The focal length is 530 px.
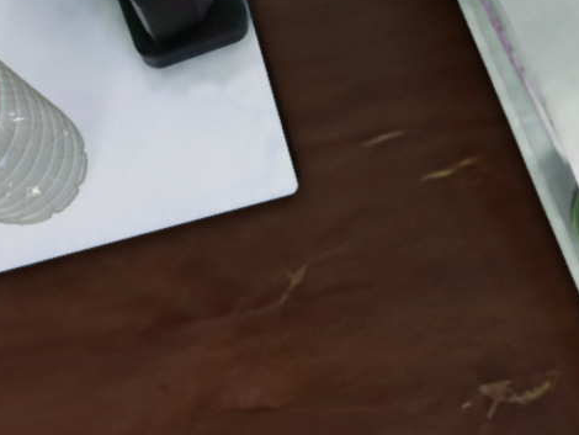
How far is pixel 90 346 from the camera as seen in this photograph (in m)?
0.275

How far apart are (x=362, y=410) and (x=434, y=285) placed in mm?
75

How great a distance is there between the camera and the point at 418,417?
272 millimetres

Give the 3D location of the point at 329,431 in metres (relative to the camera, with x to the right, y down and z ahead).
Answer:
(0.021, 0.110, 0.270)

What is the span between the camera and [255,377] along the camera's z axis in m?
0.274

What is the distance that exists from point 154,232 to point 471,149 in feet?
0.579

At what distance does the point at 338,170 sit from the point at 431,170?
0.051 m

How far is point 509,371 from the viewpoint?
27.5 centimetres

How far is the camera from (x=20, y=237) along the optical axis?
276mm

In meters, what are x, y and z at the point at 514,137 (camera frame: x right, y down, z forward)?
(0.123, -0.044, 0.294)

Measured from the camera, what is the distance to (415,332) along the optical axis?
10.95 inches

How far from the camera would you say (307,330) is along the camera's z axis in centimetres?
27.8

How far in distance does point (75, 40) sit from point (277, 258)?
0.160 m

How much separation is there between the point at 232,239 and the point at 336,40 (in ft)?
0.412

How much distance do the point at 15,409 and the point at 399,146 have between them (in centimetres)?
24.4

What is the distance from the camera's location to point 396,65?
11.79 inches

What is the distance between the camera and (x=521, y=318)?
0.280 meters

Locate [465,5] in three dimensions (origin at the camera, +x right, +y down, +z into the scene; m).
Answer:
(0.096, -0.115, 0.296)
